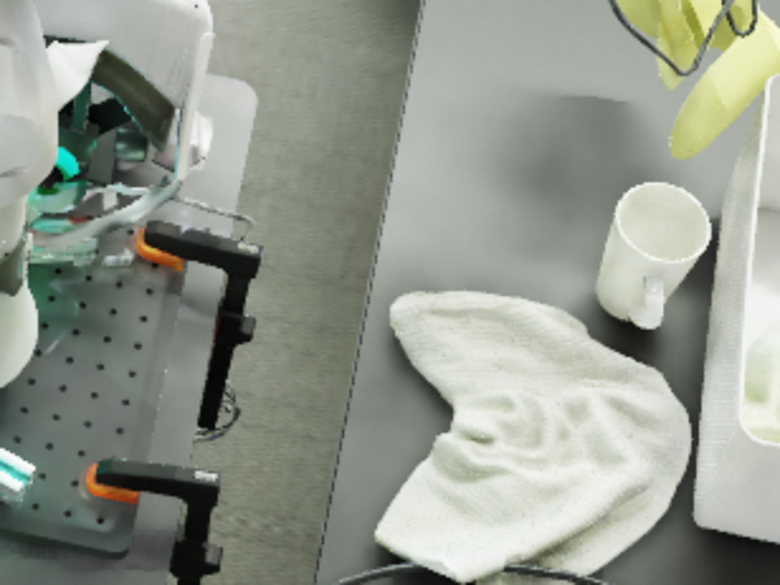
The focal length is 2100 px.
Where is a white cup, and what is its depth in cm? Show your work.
Location: (631, 287)
Edges: (609, 311), (683, 190)
Apparent size = √((683 − 609)² + (311 − 190)²) = 142 px
True size ≈ 12.4 cm
Distance from the camera = focal length × true size / apparent size = 2100 × 12.4 / 142 = 183.4 cm
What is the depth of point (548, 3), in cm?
201.4
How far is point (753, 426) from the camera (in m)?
1.755
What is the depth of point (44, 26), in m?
1.553
